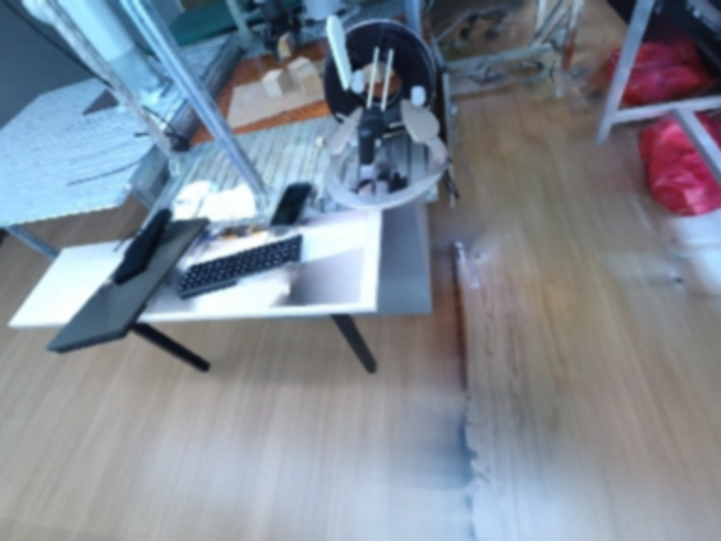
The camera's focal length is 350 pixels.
Operator: which one closer to camera, the spot at 68,295 or the keyboard @ 194,282?
Robot: the keyboard @ 194,282
Operator: Tell me the distance from the viewpoint to the spot at 34,312. No need to be exact.
Robot: 87 cm
Operator: Estimate the camera's range to the dark grey panel @ 107,316. No need to be exact.
Robot: 75 cm
